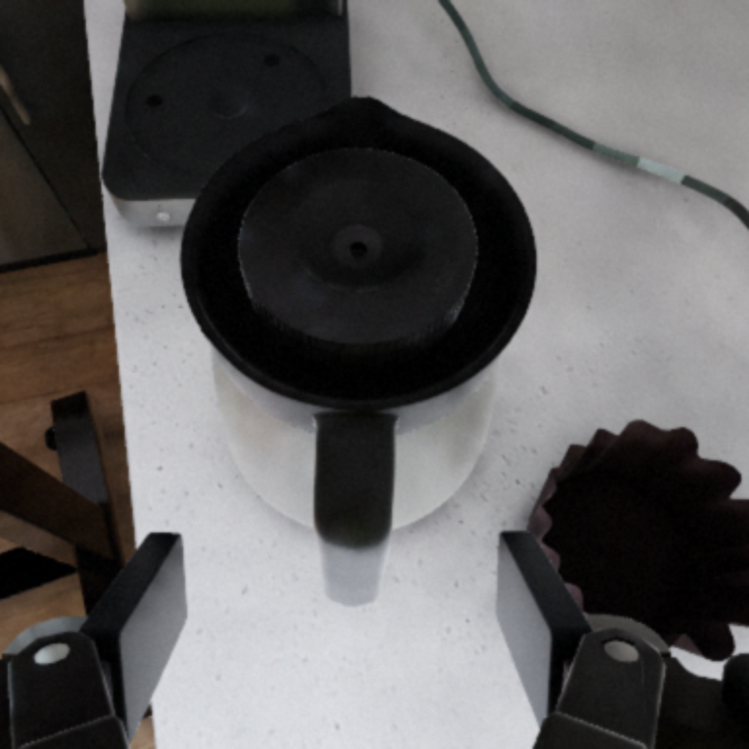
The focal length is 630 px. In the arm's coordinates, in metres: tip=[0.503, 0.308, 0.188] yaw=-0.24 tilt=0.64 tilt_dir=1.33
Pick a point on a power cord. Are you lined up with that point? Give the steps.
Power cord: at (566, 133)
Going straight down, the gripper lands at: (348, 617)
Offset right in the picture ≈ 0.166 m
Offset up in the picture ≈ 0.348 m
Picture right, in the arm's axes = (cos(yaw), sin(yaw)) = (cos(-0.24), sin(-0.24)) = (0.971, -0.238)
Picture up, in the arm's axes = (-sin(yaw), cos(yaw)) = (0.238, 0.971)
Move = offset right * picture right + offset up * picture up = 0.166 * (0.971, -0.238) + 0.348 * (0.238, 0.971) = (0.244, 0.298) m
Goal = tip + move = (0.503, 0.308) + (0.244, 0.298) = (0.747, 0.606) m
Distance to move = sqrt(0.244^2 + 0.298^2) = 0.385 m
Lined up (within 0.02 m)? 0.385 >= 0.02, so no
